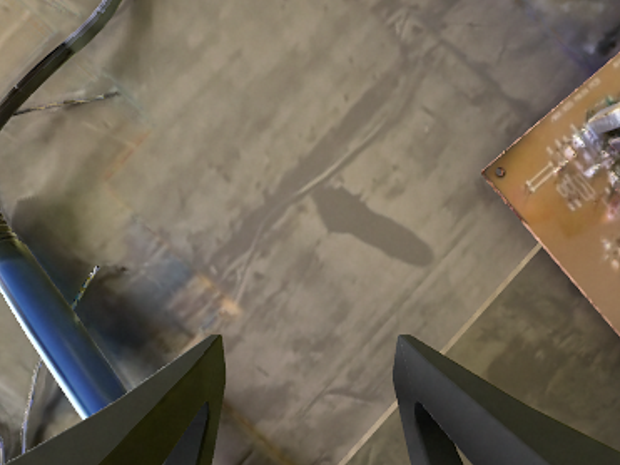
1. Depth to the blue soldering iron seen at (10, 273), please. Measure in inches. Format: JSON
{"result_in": 4.3}
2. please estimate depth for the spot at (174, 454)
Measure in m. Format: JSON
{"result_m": 0.059}
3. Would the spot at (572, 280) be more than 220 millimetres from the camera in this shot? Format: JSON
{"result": false}
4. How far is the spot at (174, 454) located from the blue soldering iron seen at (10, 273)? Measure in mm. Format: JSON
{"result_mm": 100}
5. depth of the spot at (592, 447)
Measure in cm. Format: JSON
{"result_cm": 3.6}
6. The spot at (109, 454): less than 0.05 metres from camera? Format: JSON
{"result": true}
